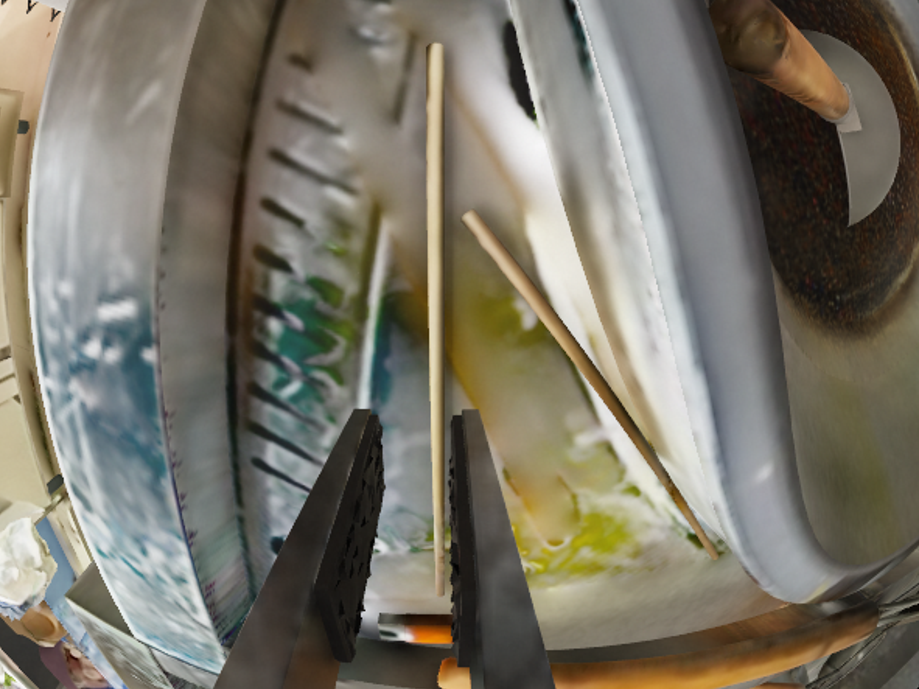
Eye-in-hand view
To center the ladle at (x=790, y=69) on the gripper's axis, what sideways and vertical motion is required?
To center the ladle at (x=790, y=69) on the tool axis, the gripper moves 0.131 metres to the right and 0.118 metres up.
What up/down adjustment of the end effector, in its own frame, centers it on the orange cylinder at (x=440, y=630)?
In the end effector's frame, the vertical correction needed to align with the orange cylinder at (x=440, y=630) is 0.176 metres down.
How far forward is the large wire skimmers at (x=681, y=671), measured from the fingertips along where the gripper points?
The fingertips would draw even with the large wire skimmers at (x=681, y=671) after a forward move of 0.005 metres.
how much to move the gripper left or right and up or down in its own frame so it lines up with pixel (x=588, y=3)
The in-plane displacement from the gripper axis to pixel (x=588, y=3) amounts to 0.041 metres to the right and 0.109 metres up.
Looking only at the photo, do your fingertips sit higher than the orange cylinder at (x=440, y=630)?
Yes.
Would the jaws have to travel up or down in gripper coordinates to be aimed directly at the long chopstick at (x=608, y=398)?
In gripper coordinates, the vertical direction toward the long chopstick at (x=608, y=398) is down.
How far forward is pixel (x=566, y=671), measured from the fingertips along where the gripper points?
The fingertips would draw even with pixel (x=566, y=671) after a forward move of 0.024 metres.
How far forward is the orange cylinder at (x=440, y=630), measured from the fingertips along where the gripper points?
The fingertips would draw even with the orange cylinder at (x=440, y=630) after a forward move of 0.060 metres.
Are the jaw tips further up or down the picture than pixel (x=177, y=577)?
The jaw tips are further up in the picture.
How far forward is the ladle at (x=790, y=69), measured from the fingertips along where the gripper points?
The fingertips would draw even with the ladle at (x=790, y=69) after a forward move of 0.027 metres.
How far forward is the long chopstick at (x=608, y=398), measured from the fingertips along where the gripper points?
The fingertips would draw even with the long chopstick at (x=608, y=398) after a forward move of 0.063 metres.
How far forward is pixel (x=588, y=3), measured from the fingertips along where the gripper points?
The fingertips would draw even with pixel (x=588, y=3) after a forward move of 0.006 metres.
